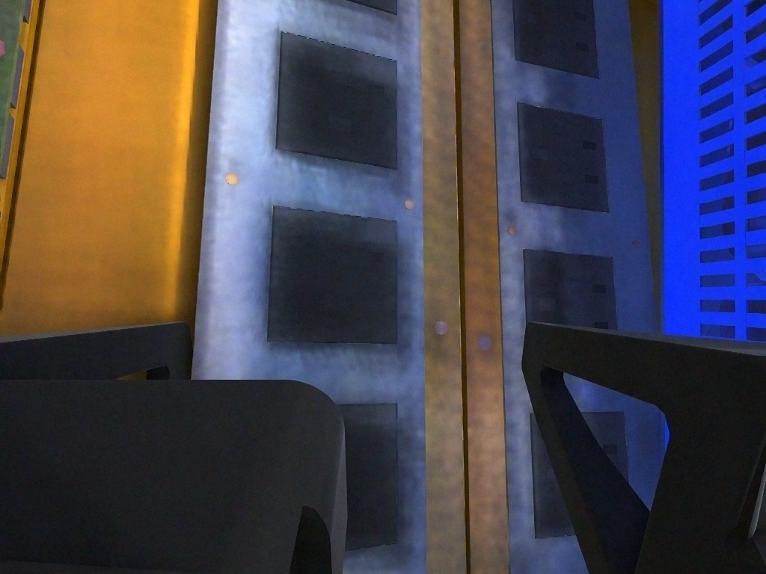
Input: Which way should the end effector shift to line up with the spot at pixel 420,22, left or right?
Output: right
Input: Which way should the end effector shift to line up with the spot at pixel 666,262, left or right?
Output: right
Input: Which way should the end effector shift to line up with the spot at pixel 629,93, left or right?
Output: right
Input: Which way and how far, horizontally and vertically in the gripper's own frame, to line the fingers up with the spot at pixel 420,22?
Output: right: 20 millimeters, then up: 90 millimeters
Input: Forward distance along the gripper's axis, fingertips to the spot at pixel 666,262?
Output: approx. 35 millimeters
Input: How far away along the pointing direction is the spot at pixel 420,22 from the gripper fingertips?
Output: approx. 73 millimeters
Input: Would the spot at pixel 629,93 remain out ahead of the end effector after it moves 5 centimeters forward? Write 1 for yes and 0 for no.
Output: 1
